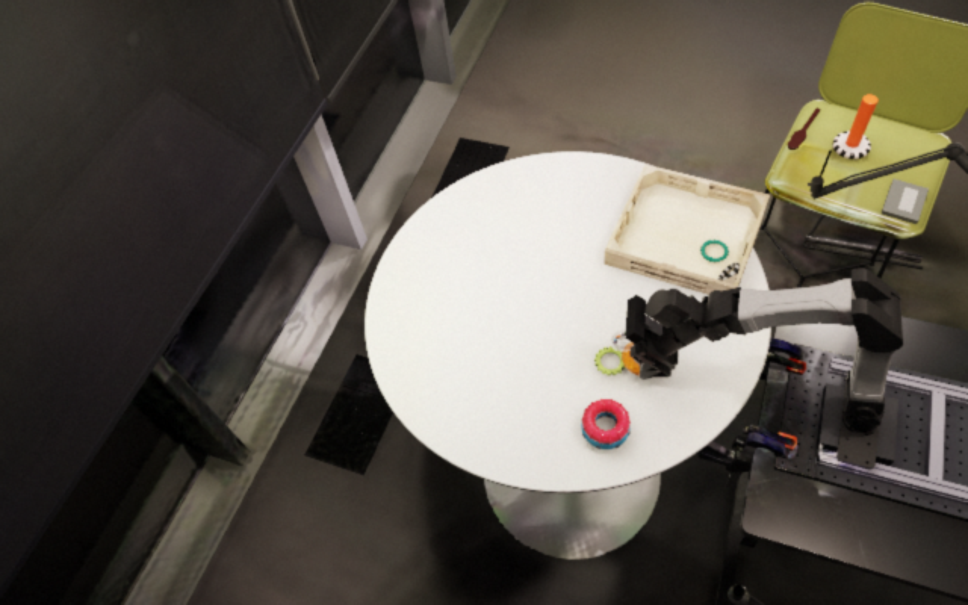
Input: Any idea how wide the red ring @ 620,428 is? (Unit: centimeters) Roughly is fine.
Output: 9 cm
Input: width check, the wooden crate @ 678,220 vs 40 cm: is it wider
Write 1 for yes and 0 for no.
Output: 0
Input: Which one is less deep in the scene, the wooden crate @ 678,220 or the stacking post @ 859,145?
Output: The wooden crate
Input: Along the viewing direction, how far away is the grey box @ 896,203? (Unit: centimeters) Roughly is fine.
Output: 214 cm
